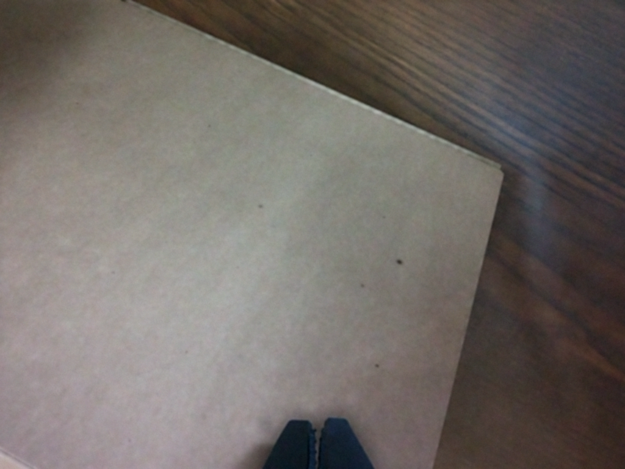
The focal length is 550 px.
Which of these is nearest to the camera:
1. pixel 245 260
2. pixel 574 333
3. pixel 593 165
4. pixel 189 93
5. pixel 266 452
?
pixel 266 452

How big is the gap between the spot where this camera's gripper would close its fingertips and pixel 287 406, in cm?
1.4

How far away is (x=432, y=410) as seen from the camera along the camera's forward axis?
11.2cm

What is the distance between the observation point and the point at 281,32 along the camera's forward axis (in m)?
0.304

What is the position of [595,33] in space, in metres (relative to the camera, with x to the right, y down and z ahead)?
(0.158, -0.112, 0.305)

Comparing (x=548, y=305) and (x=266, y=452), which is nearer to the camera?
(x=266, y=452)

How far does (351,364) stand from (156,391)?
1.56 inches

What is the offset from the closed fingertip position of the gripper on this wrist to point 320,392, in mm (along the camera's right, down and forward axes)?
(1, -5, 16)

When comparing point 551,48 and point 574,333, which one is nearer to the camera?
point 574,333

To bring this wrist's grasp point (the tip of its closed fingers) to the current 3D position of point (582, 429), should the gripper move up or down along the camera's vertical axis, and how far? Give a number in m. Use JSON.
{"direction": "down", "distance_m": 0.053}

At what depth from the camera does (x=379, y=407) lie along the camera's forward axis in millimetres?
110

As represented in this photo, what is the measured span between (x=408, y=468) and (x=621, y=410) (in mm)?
198

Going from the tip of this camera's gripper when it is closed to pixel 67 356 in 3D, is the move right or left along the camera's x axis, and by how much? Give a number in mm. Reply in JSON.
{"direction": "left", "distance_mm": 47}

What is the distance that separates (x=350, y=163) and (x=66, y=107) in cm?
8.0

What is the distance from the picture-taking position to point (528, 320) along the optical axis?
0.263 meters

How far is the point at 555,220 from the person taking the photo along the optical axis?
27.6 cm

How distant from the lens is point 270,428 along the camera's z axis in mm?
102

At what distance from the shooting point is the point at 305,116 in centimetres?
17.0

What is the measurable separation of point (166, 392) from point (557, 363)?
214 mm

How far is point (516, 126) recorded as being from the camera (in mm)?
290

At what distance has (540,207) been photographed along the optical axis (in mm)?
278

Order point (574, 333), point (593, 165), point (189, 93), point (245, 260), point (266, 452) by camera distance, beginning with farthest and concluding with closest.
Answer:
1. point (593, 165)
2. point (574, 333)
3. point (189, 93)
4. point (245, 260)
5. point (266, 452)

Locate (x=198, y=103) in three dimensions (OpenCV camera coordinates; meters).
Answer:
(-0.034, -0.039, 0.162)

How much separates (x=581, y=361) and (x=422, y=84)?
0.529 feet

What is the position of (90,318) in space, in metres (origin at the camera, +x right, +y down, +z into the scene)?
(-0.044, 0.017, 0.109)

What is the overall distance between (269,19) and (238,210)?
0.204 m

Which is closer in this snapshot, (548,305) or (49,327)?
(49,327)
